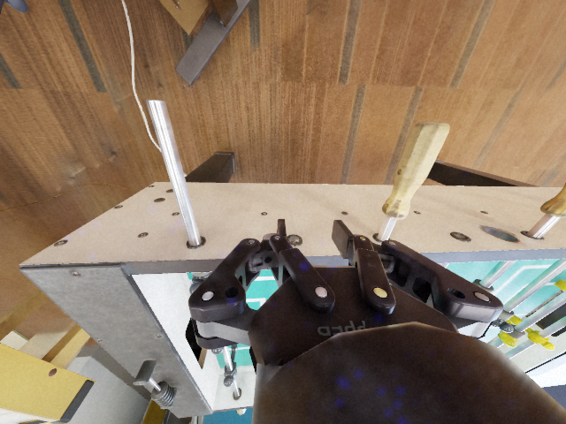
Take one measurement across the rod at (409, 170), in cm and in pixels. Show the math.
True size ≈ 17.0 cm
Endpoints: (376, 238), (434, 122)
Size in pixels = √((434 - 376)² + (238 - 122)²) = 130 px
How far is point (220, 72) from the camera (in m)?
0.783
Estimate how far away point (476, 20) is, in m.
0.769
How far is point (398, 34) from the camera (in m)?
0.769
